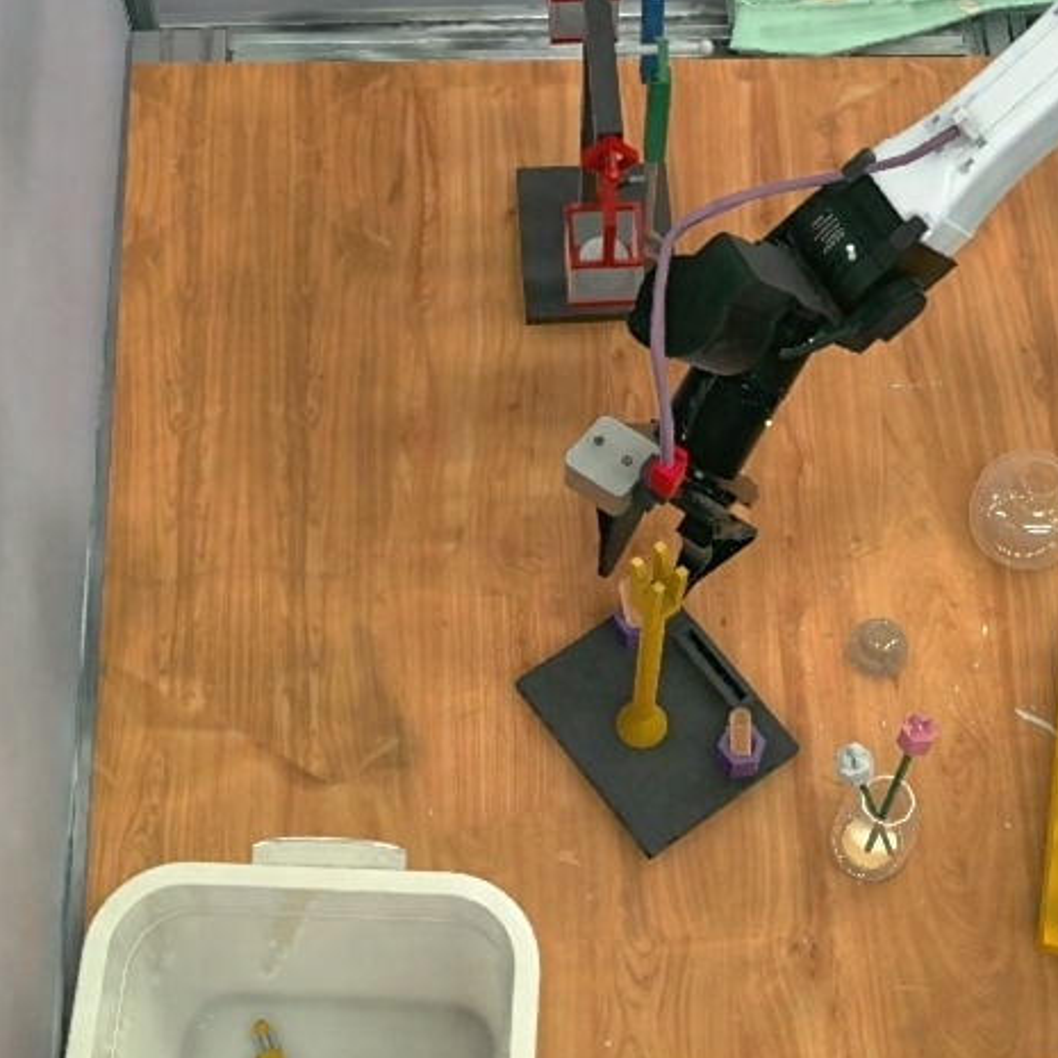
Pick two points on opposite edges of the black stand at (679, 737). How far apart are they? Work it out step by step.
Physical size: about 14.5 cm
Endpoints: (598, 626), (728, 805)
Size in the image = sqrt((728 - 598)^2 + (805 - 626)^2) = 221 px
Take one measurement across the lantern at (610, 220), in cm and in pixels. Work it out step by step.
Physical size: about 4.6 cm
Endpoints: (567, 220), (641, 220)
Size in the image = 641 - 567 = 74 px
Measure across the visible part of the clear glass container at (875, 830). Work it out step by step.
Physical size: about 5.4 cm
Endpoints: (832, 830), (916, 830)
Size in the image = 916 - 832 = 84 px
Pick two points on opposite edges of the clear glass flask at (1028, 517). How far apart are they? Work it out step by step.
Physical size: about 7.8 cm
Endpoints: (1028, 451), (1028, 568)
Size in the image = 568 - 451 = 117 px
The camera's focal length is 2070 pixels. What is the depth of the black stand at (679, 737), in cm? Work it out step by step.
Depth = focal length * physical size / size in the image = 2070 * 14.5 / 221 = 135.8 cm
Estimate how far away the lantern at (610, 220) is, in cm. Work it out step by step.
Depth = focal length * physical size / size in the image = 2070 * 4.6 / 74 = 128.7 cm
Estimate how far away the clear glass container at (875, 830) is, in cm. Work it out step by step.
Depth = focal length * physical size / size in the image = 2070 * 5.4 / 84 = 133.1 cm
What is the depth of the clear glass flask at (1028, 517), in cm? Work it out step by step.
Depth = focal length * physical size / size in the image = 2070 * 7.8 / 117 = 138.0 cm
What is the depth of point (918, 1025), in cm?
124.2
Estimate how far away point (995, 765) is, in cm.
132.0
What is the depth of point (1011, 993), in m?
1.253
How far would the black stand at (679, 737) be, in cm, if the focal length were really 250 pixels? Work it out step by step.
Depth = focal length * physical size / size in the image = 250 * 14.5 / 221 = 16.4 cm
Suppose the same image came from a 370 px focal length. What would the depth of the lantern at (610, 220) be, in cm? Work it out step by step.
Depth = focal length * physical size / size in the image = 370 * 4.6 / 74 = 23.0 cm
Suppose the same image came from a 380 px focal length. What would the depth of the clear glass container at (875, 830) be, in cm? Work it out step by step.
Depth = focal length * physical size / size in the image = 380 * 5.4 / 84 = 24.4 cm
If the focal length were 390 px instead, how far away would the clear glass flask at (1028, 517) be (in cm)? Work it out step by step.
Depth = focal length * physical size / size in the image = 390 * 7.8 / 117 = 26.0 cm
